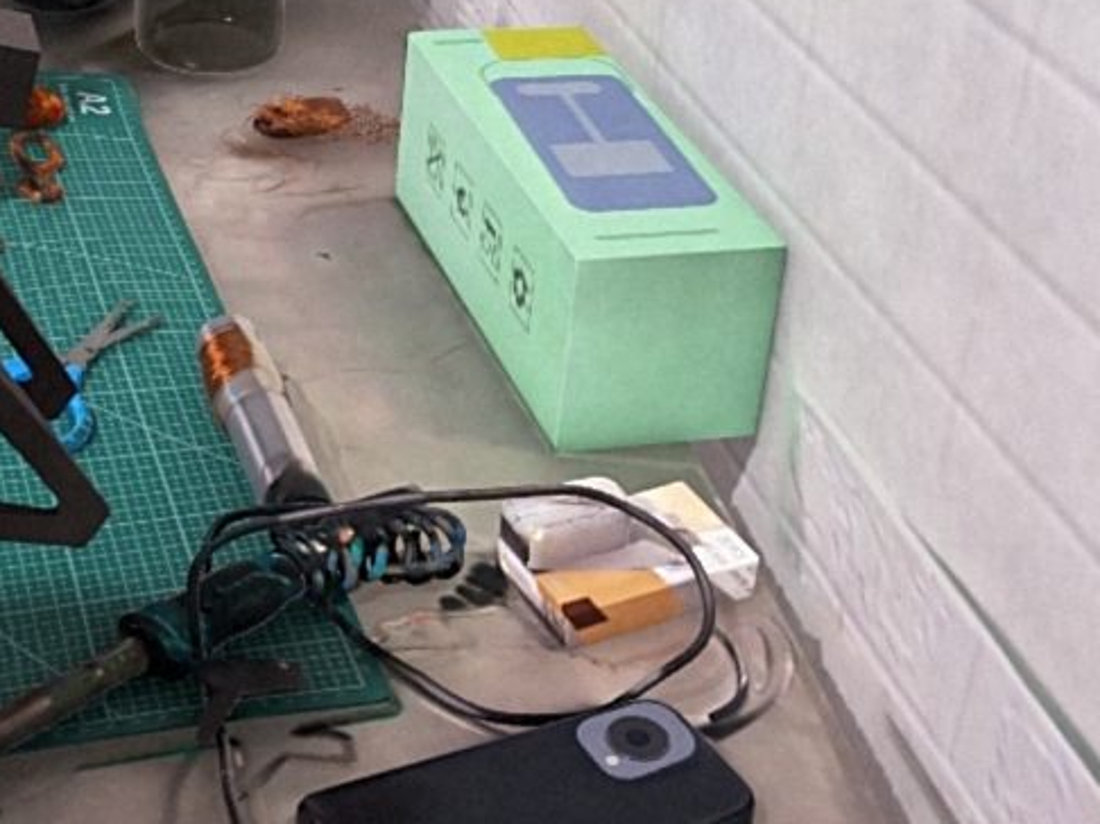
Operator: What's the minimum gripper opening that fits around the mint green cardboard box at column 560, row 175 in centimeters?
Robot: It measures about 15.7 centimetres.
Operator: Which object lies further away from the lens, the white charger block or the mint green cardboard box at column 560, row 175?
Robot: The more distant is the mint green cardboard box.
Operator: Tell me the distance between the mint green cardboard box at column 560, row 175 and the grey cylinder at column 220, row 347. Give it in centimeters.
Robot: Roughly 19.1 centimetres.
